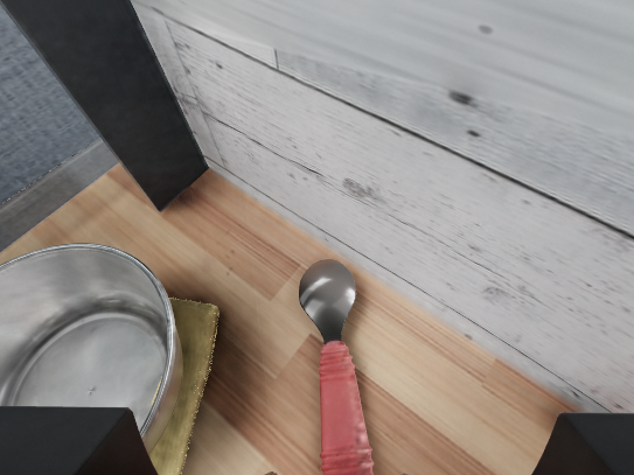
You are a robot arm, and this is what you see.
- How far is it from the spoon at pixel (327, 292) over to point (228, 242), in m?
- About 0.080 meters.
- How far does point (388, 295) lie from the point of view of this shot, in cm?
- About 22.0 centimeters.
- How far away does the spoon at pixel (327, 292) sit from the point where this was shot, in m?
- About 0.206 meters.
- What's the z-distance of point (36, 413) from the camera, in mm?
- About 47 millimeters.
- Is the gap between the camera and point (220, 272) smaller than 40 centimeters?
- Yes.
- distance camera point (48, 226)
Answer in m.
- About 0.262 meters.
